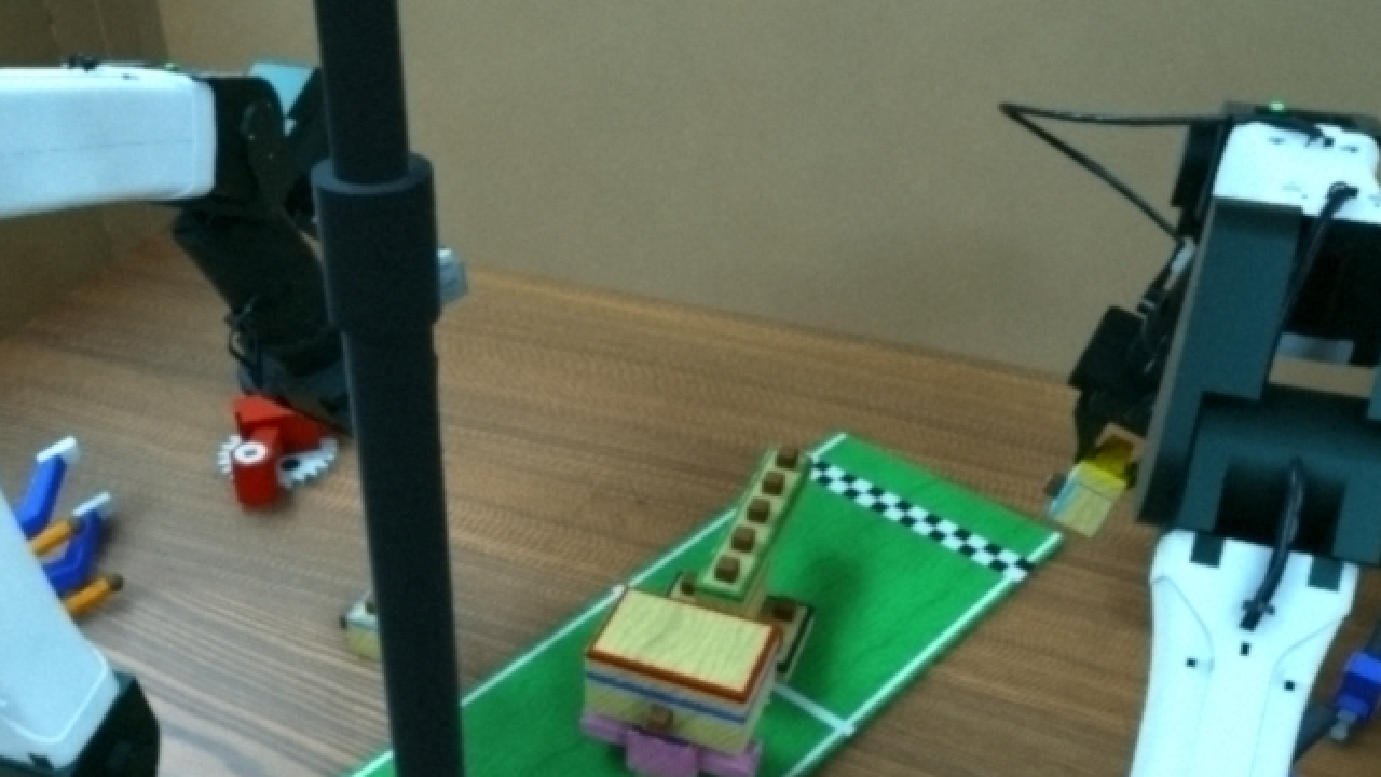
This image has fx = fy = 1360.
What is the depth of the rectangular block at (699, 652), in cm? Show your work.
Actual span ≈ 9.7 cm
Edge pixels: (602, 624), (766, 672)
Apparent span = √((766 − 602)² + (672 − 624)²) = 171 px
Distance from the camera = focal length × actual span / apparent span = 1360 × 9.7 / 171 = 77.1 cm
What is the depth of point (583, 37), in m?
1.162
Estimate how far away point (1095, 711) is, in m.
0.856
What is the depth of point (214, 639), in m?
0.930
